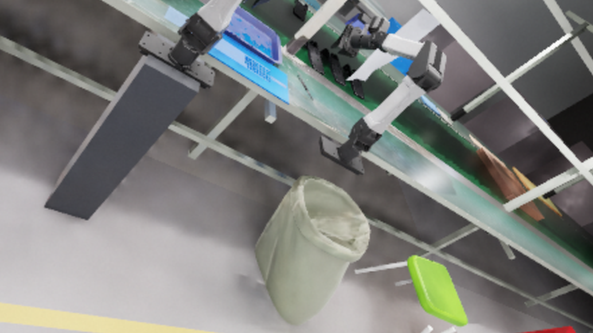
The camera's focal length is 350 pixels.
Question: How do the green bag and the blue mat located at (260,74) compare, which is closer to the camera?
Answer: From the camera's viewpoint, the closer of the green bag and the blue mat located at (260,74) is the blue mat.

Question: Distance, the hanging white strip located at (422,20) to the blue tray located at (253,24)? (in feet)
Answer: From the hanging white strip located at (422,20) to the blue tray located at (253,24) it is 2 ft.

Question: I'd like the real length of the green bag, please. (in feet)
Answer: Judging from the image, the green bag is about 2 ft long.

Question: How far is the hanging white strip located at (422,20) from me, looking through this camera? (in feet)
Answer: The hanging white strip located at (422,20) lies at roughly 5 ft from the camera.

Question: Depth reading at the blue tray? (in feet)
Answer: Looking through the camera, the blue tray is about 4 ft away.

